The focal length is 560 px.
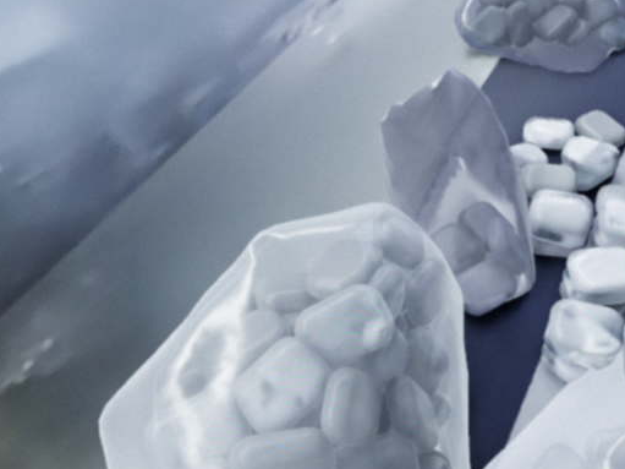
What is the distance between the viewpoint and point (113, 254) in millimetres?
674

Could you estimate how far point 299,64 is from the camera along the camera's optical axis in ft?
2.784

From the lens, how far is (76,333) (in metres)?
0.614

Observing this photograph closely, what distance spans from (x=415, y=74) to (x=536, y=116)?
188 millimetres

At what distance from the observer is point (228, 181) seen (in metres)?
0.715

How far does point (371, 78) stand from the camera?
2.616 feet

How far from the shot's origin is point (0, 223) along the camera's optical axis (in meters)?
0.611

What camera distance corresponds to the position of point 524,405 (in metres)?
0.468

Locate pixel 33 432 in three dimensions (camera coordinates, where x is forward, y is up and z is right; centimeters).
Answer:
(55.3, -17.8, -24.3)

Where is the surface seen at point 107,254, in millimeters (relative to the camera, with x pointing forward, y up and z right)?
(676, -22, -222)

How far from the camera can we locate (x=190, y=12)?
2.324ft

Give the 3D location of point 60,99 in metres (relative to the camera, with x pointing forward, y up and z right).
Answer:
(0.615, 0.136, -0.246)

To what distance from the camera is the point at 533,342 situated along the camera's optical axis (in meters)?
0.504

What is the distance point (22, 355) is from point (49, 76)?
27.6 centimetres
